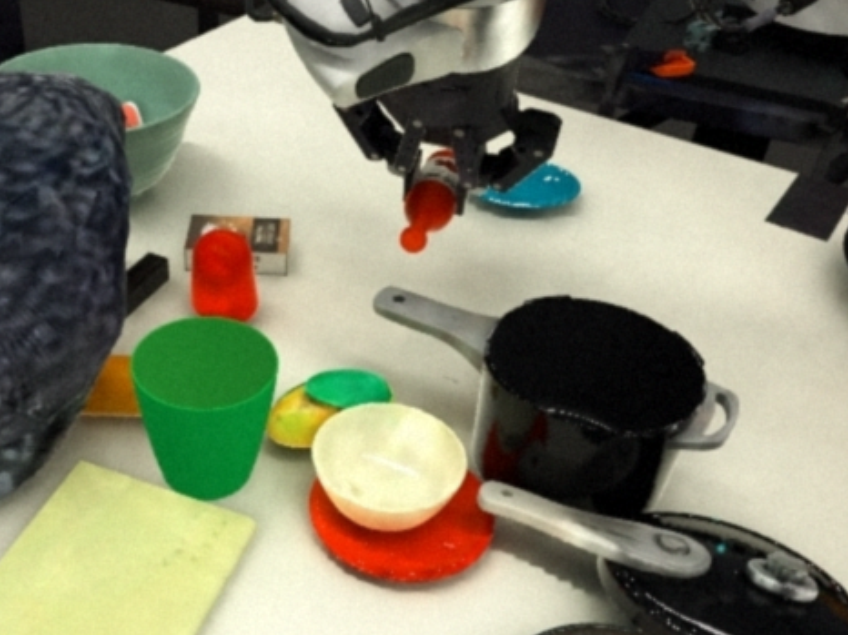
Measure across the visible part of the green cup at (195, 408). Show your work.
Actual size: about 6.7 cm
Edges: (140, 408), (271, 408)
Size in pixels = 271 - 140 = 131 px
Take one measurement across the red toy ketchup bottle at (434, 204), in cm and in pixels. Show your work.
Actual size: about 3.3 cm
Edges: (409, 191), (454, 214)
Size in pixels = sqrt((454 - 409)^2 + (214 - 191)^2) = 51 px
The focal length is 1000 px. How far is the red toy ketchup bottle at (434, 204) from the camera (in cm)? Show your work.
Depth = focal length * actual size / size in pixels = 1000 * 3.3 / 51 = 64.7 cm
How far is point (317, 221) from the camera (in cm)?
78.9
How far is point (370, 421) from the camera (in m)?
0.563
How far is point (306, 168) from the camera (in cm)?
85.7
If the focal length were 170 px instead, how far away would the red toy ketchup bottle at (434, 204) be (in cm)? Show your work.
Depth = focal length * actual size / size in pixels = 170 * 3.3 / 51 = 11.0 cm
